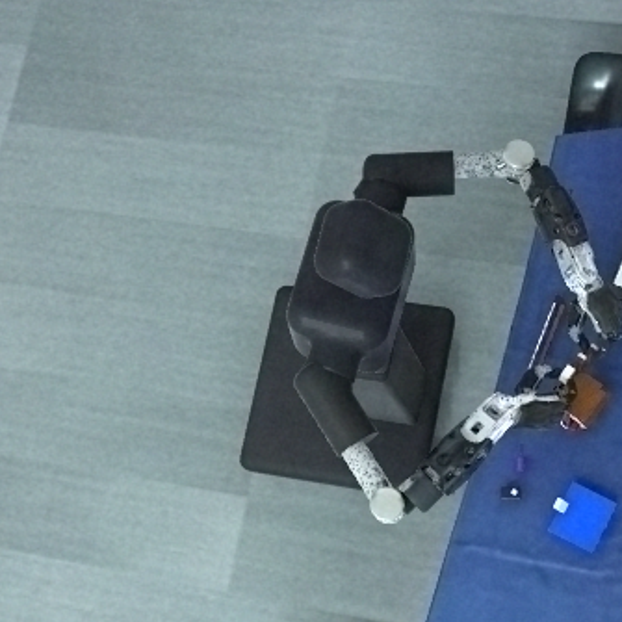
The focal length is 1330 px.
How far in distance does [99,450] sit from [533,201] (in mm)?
1663

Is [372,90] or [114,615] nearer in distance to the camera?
[114,615]

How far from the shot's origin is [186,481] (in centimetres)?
365.7

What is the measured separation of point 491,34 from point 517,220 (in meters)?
0.58

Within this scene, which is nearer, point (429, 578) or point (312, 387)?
point (312, 387)

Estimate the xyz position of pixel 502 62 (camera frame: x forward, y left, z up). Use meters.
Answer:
(3.814, -0.546, 0.710)

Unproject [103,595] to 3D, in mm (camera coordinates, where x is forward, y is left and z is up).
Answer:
(3615, 565, -772)

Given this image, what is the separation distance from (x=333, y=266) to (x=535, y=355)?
67.6cm

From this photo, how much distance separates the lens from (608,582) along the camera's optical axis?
8.664 ft

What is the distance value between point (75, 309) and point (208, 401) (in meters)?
0.51

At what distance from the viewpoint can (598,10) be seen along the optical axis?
12.449ft

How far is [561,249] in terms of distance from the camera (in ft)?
8.31

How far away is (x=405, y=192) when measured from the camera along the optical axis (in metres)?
2.61

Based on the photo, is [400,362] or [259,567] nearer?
[400,362]

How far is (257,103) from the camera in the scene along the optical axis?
3.95 m

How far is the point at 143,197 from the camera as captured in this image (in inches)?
155.26

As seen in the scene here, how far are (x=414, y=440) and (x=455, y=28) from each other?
124.8 cm

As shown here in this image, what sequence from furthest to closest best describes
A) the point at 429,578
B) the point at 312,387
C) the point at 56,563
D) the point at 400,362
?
the point at 56,563, the point at 429,578, the point at 400,362, the point at 312,387

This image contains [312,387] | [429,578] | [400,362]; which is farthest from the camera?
[429,578]

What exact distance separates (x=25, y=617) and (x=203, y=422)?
2.356 feet

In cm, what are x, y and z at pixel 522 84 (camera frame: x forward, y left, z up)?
(378.0, -60.0, 64.2)

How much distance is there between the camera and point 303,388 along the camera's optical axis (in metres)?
2.48

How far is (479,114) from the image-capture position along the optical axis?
148.91 inches
